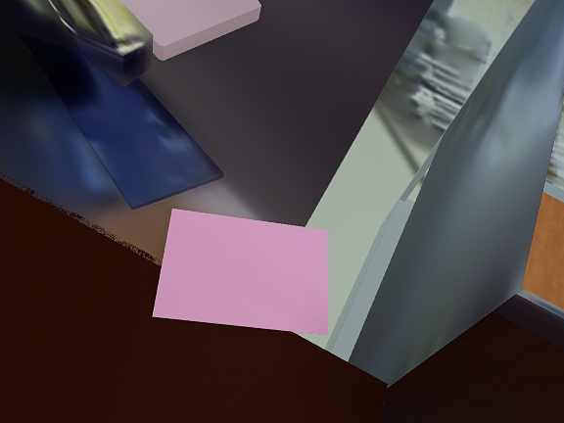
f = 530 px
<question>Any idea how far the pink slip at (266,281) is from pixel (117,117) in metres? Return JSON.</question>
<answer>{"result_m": 0.212}</answer>
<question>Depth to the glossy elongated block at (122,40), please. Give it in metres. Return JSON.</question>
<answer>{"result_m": 0.505}</answer>
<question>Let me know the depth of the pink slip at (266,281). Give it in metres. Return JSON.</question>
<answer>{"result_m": 0.447}</answer>
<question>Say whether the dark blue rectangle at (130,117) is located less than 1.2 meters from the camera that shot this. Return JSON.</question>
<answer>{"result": true}</answer>
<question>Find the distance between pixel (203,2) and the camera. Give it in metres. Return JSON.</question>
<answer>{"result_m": 0.596}</answer>
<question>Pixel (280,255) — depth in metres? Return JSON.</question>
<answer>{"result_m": 0.464}</answer>
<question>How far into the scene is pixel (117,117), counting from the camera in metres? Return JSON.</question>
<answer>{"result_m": 0.504}</answer>
